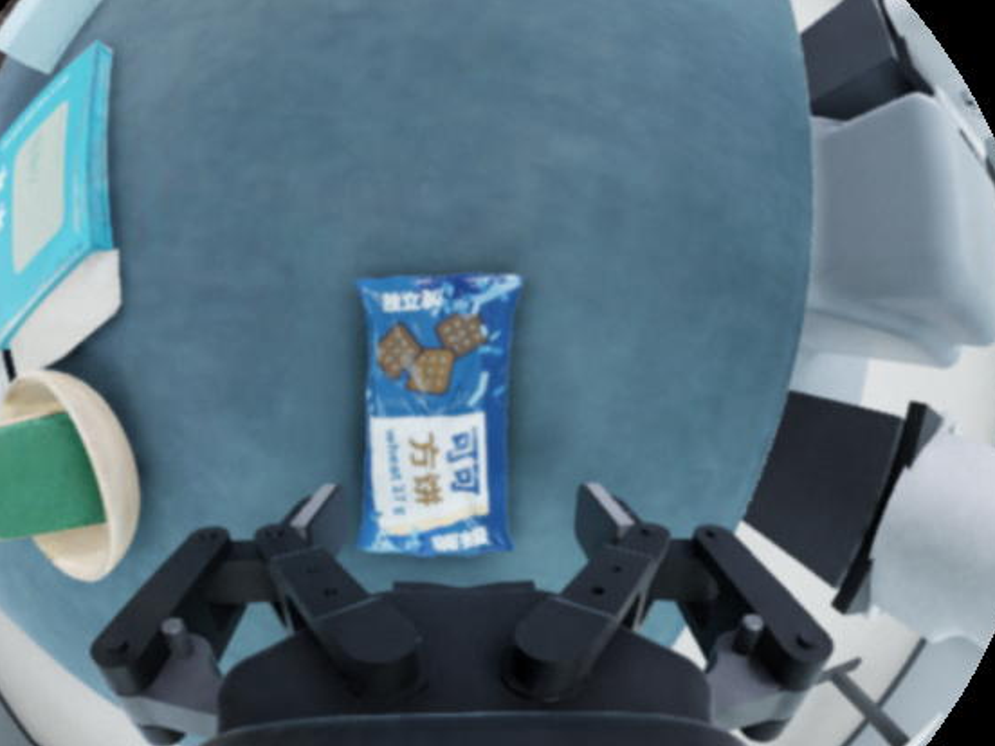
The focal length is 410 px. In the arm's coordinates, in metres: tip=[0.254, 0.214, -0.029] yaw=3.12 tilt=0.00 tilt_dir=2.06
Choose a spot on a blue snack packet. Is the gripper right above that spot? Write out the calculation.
Blue snack packet: at (449, 339)
Going straight down, the gripper lands at: (461, 498)
Offset right in the picture ≈ -0.004 m
Offset up in the picture ≈ 0.061 m
Picture right, in the arm's axes = (cos(yaw), sin(yaw)) = (cos(3.12), sin(3.12)) = (-1.000, 0.022)
Picture up, in the arm's axes = (-sin(yaw), cos(yaw)) = (-0.022, -1.000)
Move = offset right × picture right + offset up × picture up = -0.004 × (-1.000, 0.022) + 0.061 × (-0.022, -1.000) = (0.003, -0.061) m
Goal = tip + move = (0.254, 0.214) + (0.003, -0.061) = (0.257, 0.153) m
Distance to move = √(0.003² + (-0.061)²) = 0.061 m
Lined up (within 0.02 m)? 0.061 ≥ 0.02, so no
